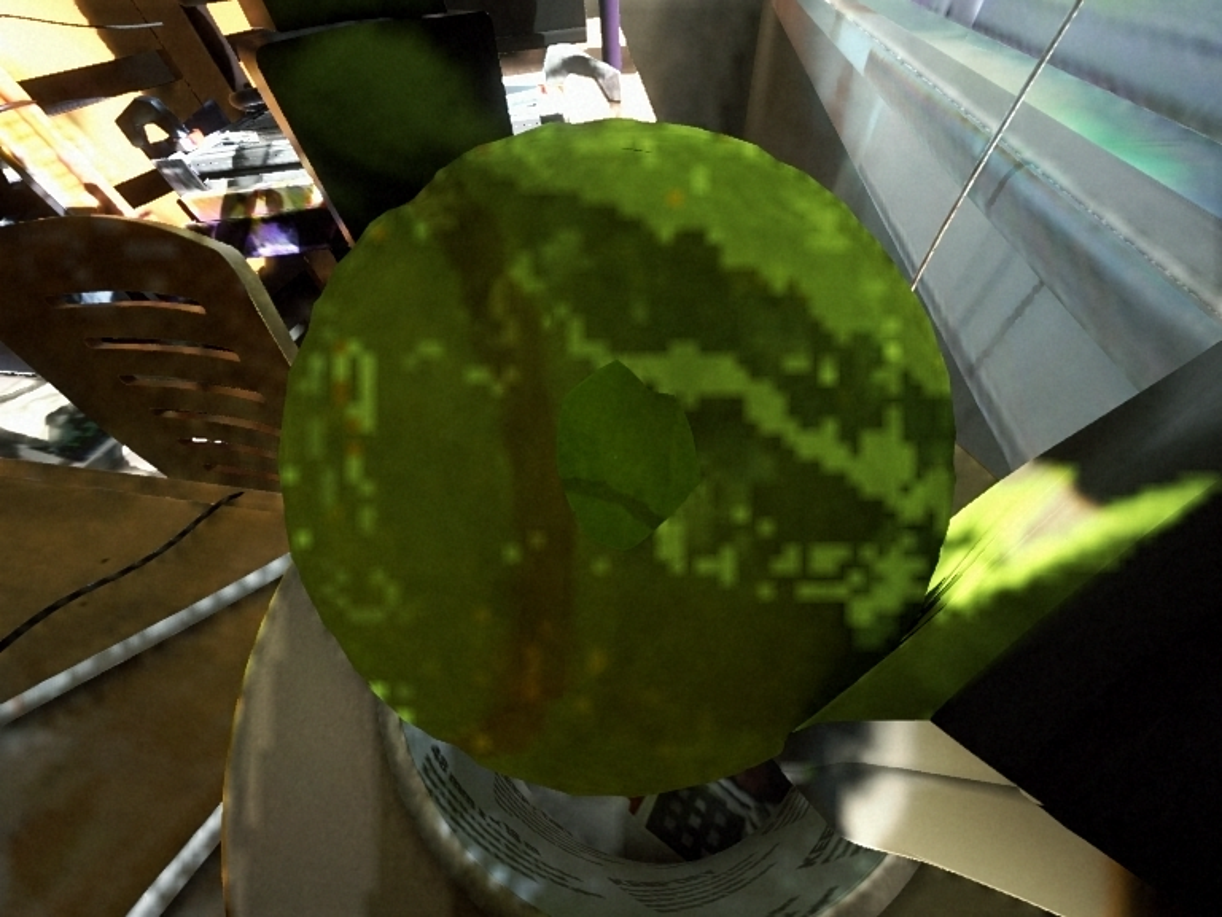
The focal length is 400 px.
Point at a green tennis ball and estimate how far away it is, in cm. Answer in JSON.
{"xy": [505, 503], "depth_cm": 1.8}
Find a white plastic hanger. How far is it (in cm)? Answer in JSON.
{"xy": [198, 610], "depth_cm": 15.9}
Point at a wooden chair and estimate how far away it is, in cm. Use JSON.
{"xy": [56, 354], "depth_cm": 40.5}
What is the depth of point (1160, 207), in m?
0.138
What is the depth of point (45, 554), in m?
0.189
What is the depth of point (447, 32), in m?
0.039
